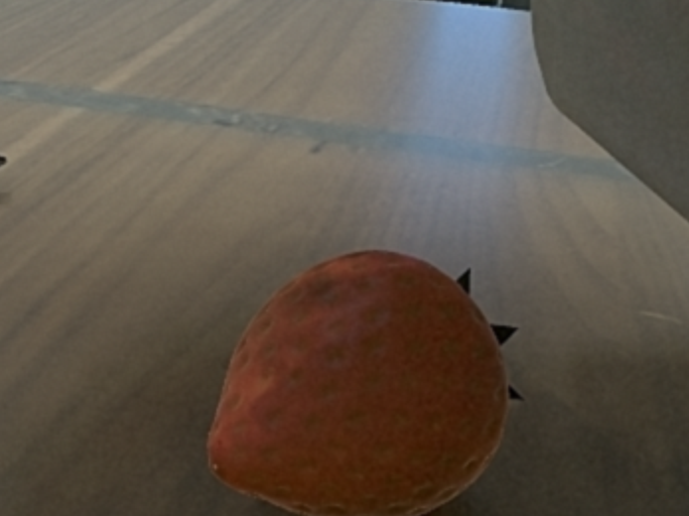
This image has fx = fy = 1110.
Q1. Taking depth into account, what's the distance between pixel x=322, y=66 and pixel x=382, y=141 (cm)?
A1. 8.7

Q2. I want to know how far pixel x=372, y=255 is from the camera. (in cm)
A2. 17.3

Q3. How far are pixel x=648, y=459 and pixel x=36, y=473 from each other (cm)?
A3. 10.9

